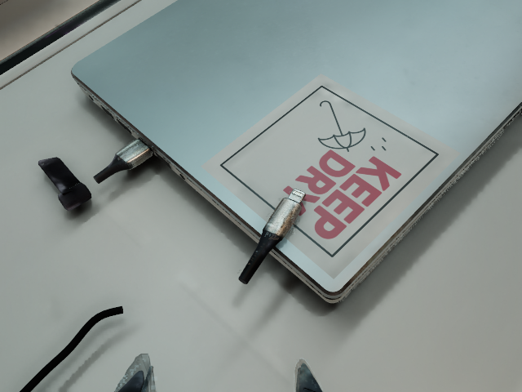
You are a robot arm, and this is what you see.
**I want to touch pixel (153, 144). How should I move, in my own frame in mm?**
left by 51 millimetres; up by 8 millimetres; forward by 159 millimetres

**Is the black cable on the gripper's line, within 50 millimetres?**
no

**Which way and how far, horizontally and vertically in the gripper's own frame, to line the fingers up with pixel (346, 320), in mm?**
right by 45 millimetres; down by 49 millimetres

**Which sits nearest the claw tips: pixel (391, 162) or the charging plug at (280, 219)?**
the charging plug at (280, 219)

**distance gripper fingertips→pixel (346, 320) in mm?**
108 millimetres

